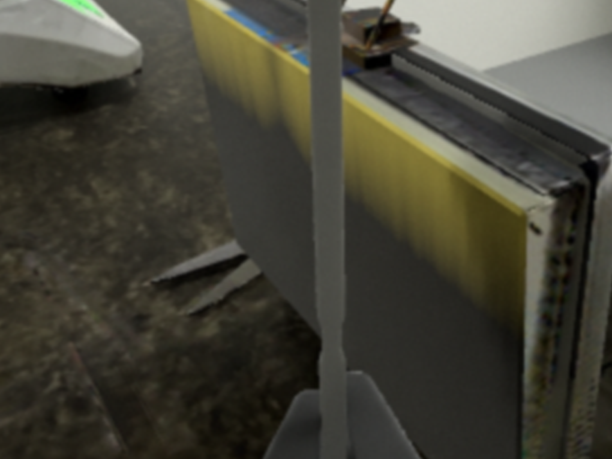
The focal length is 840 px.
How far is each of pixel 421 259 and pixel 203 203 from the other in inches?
11.82

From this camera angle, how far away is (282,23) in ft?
0.96

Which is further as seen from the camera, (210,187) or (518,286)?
(210,187)

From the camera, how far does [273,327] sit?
41.8 cm

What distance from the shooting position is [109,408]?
0.38 meters

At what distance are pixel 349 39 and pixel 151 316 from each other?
218 millimetres

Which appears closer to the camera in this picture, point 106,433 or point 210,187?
point 106,433

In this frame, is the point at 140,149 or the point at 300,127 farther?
the point at 140,149

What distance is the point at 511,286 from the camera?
201 millimetres

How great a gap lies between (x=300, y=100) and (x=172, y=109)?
38.6 cm

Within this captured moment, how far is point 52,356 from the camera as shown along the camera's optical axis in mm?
410

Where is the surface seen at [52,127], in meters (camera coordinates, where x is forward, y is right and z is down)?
(0.625, -0.186, -0.076)

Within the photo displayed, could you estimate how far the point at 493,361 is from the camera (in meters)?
0.22

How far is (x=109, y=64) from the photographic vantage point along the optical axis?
2.093 ft

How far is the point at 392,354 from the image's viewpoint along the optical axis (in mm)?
283

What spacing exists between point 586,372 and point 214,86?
0.19 m

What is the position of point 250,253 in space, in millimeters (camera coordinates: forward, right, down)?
(391, -25, 11)
